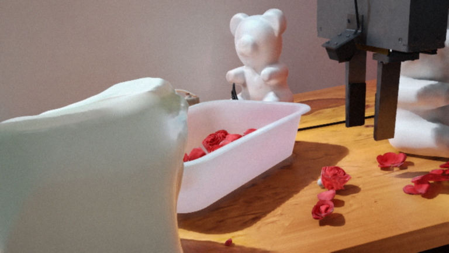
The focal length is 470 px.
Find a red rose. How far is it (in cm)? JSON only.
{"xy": [338, 176], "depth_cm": 52.9}
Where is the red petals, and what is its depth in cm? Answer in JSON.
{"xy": [386, 163], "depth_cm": 59.6}
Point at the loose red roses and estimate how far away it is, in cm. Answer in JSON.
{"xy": [418, 188], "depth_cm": 50.0}
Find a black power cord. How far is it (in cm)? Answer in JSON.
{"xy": [318, 126], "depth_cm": 80.5}
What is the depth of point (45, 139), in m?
0.329
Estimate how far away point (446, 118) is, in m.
0.598
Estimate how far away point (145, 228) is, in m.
0.355
